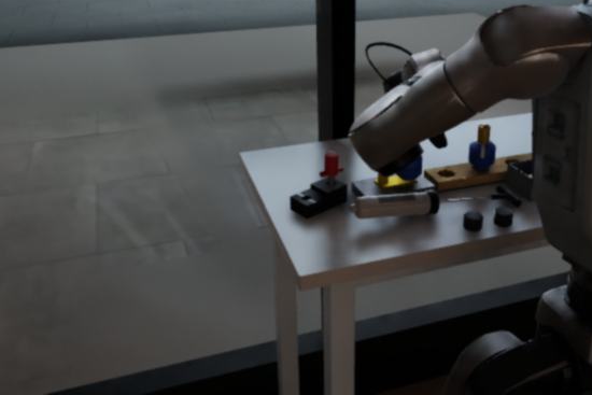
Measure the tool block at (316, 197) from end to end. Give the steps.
Actual size ≈ 10.1 cm
Endpoints: (290, 209), (346, 185)
Size in pixels = √((346 - 290)² + (209 - 185)²) = 61 px
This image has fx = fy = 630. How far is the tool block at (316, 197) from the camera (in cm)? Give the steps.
Distance from the camera = focal length × actual size / size in pixels = 630 × 10.1 / 61 = 104.3 cm
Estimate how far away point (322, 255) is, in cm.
91.9
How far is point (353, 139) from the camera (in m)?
0.711
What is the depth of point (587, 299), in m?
0.737
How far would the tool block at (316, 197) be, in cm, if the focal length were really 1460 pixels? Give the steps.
Distance from the camera = focal length × actual size / size in pixels = 1460 × 10.1 / 61 = 241.7 cm
